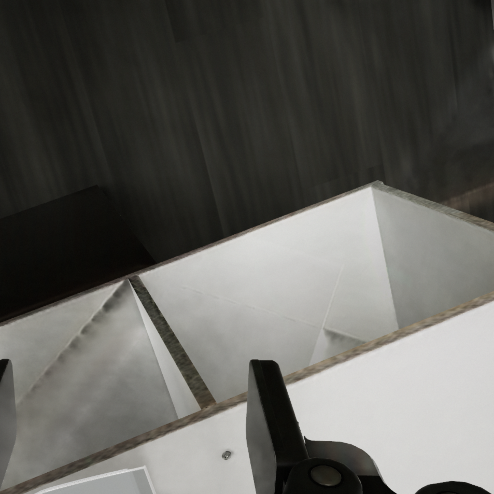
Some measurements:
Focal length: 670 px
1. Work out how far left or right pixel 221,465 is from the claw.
Right by 4.8 centimetres.
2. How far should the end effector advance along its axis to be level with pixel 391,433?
27.6 centimetres.
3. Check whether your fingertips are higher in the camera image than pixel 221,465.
Yes.
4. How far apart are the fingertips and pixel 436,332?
37.7 centimetres.
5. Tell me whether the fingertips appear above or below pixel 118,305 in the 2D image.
Below.
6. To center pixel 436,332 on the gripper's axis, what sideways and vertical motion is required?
Right by 20.1 centimetres and down by 13.7 centimetres.
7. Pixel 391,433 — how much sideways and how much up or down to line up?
Right by 17.4 centimetres and down by 21.4 centimetres.
